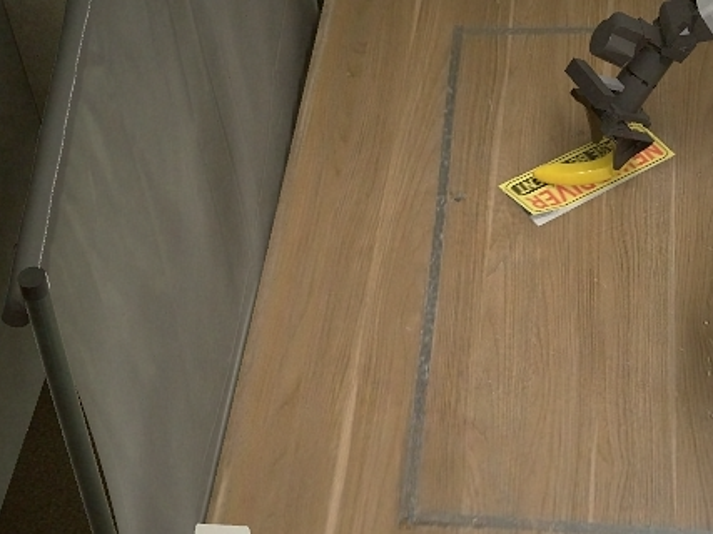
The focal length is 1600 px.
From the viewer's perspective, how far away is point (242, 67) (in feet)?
7.78

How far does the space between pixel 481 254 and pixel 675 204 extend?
0.31m

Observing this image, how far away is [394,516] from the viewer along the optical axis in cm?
213.3

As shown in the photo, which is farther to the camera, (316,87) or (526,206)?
(316,87)

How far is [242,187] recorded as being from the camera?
2324 millimetres

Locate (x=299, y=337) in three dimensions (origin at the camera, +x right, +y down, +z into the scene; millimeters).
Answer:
(-84, 105, 2366)

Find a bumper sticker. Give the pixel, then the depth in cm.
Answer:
(556, 196), 251.1 cm

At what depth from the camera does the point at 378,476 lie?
218.0cm

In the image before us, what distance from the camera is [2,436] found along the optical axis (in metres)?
3.27

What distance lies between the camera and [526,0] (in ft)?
9.39

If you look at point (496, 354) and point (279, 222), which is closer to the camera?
point (496, 354)

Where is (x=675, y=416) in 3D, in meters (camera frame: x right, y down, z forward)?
(0.438, 0.205, 2.201)

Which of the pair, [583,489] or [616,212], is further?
[616,212]

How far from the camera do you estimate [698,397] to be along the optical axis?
7.278 ft

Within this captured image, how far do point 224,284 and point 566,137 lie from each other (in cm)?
70.0

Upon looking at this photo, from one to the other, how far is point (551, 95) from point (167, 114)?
3.161 ft

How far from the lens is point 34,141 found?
11.159 ft

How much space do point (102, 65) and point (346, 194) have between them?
1.00m
